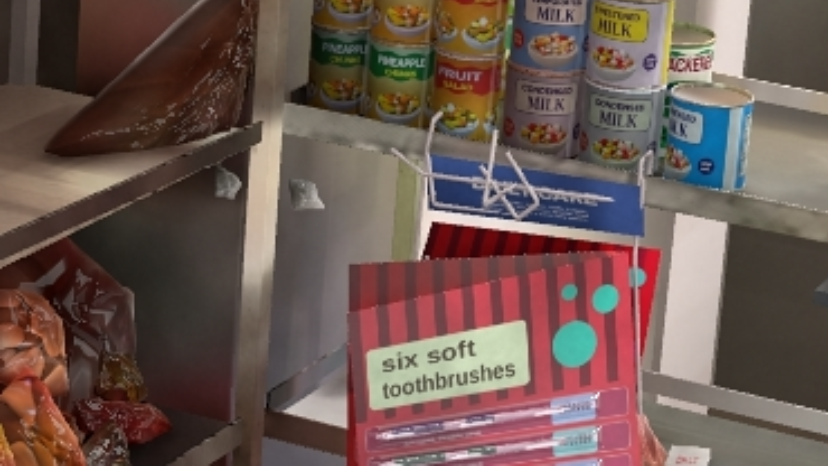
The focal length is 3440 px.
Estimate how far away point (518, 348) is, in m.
2.902
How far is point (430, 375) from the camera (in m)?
2.878
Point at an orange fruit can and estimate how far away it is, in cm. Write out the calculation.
Position in the image: (484, 36)
Opposite edges: (441, 5), (507, 11)
Span in pixels = √((507 - 441)² + (11 - 5)²) = 66 px
Physical span ≈ 5.8 cm
Distance = focal length × physical span / span in pixels = 3440 × 5.8 / 66 = 302.3 cm
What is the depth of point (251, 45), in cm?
310.1
